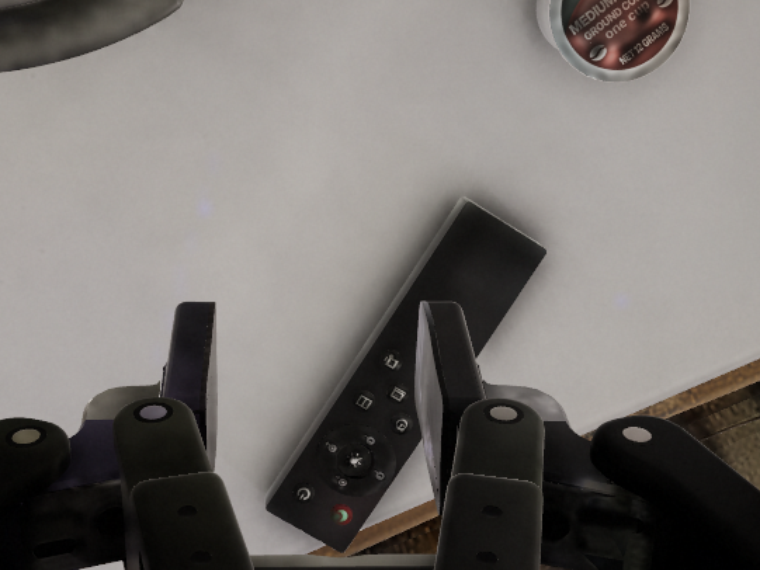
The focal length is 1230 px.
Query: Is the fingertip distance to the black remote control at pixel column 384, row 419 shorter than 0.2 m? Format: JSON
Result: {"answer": false}
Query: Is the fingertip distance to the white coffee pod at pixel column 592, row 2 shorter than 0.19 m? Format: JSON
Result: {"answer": false}
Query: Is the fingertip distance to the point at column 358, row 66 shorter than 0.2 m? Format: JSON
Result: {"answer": false}
